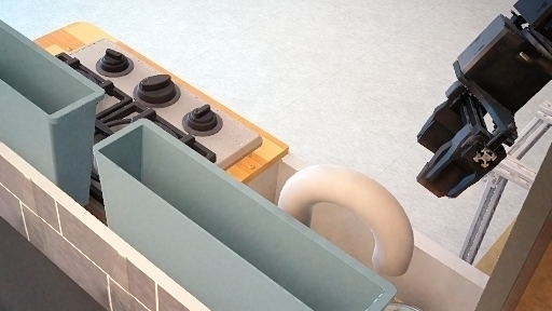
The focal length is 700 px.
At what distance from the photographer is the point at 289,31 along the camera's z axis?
78.64 inches

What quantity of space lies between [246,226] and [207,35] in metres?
1.483

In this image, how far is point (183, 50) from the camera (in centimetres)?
188.4

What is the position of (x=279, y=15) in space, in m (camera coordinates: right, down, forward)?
(0.011, -0.411, 2.059)

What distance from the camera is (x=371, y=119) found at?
173.0cm

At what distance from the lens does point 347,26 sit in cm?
204.6

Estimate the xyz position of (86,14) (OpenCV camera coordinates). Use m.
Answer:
(-0.534, -0.397, 1.975)

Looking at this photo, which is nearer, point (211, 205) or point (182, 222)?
point (182, 222)

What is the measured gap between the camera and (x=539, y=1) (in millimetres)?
406

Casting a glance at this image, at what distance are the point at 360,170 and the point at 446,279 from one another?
33.80 inches

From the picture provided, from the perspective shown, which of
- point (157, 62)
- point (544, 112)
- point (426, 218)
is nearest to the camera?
point (544, 112)

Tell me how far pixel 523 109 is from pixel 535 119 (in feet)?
3.024

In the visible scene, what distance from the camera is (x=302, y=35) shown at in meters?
1.990

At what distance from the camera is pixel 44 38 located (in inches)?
37.39

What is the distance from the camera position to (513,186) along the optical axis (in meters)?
1.591

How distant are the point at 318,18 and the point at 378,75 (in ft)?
1.002

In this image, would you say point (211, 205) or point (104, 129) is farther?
point (104, 129)
